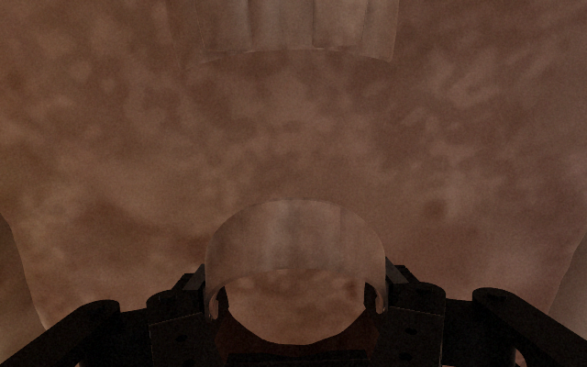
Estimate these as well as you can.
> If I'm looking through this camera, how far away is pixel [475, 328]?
9.9 cm.
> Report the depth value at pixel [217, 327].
12.9 cm.
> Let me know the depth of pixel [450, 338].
10.1 cm.
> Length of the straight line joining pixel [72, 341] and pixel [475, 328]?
10.1 cm.
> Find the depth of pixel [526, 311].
9.4 cm.
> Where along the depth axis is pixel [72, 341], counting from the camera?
8.7 cm.
